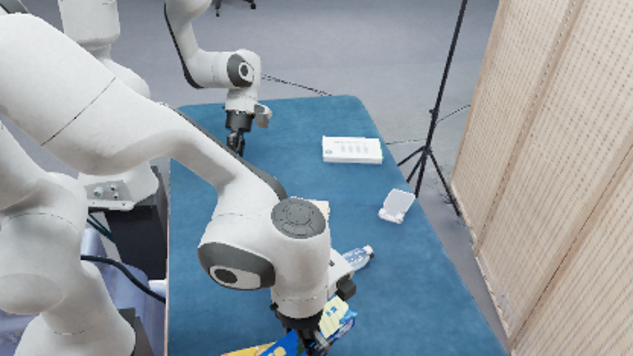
Judge whether the spot at pixel <260, 119> lies more than 0.5 m away from the camera. Answer: yes
Work out how much farther the white box near <353, 152> lies from the camera than the spot at pixel <99, 46> does. Report lengths in metres. Answer: ~0.45 m
Give me the depth of the white phone stand near <397, 200>. Report lengths in metres. Answer: ~1.28 m
Of the black tripod near <426, 149> and the spot at pixel <364, 174>, which sits deeper in the scene? Answer: the black tripod near <426, 149>
In terms of depth, which comes first from the camera: the spot at pixel <335, 273> or the spot at pixel <574, 336>? Answer: the spot at pixel <335, 273>
Depth of the spot at pixel <218, 224> from the viewer in metres? Answer: ~0.62 m
In this picture, how far from the camera is the spot at pixel <279, 131> in metres? Answer: ~1.59 m
